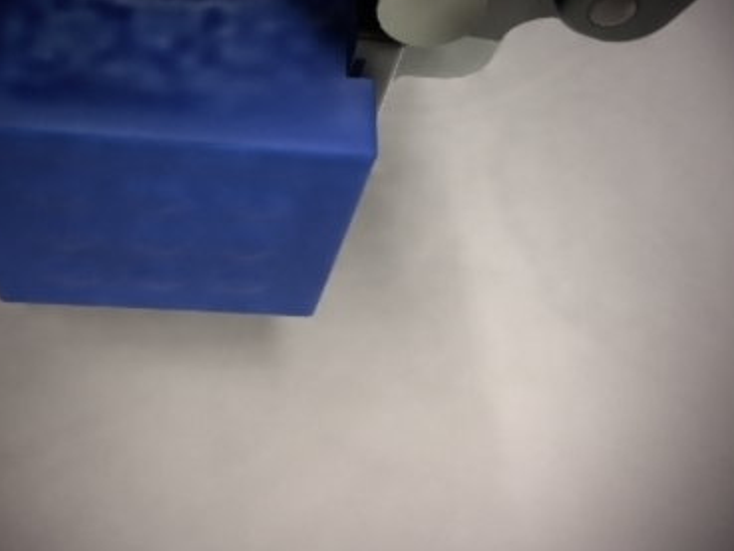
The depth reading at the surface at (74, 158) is 4.0 in.
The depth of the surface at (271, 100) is 4.1 in.
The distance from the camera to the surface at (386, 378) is 9.1 in.
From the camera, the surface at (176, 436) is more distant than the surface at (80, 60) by 4.4 in.
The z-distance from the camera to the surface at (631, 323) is 10.0 in.
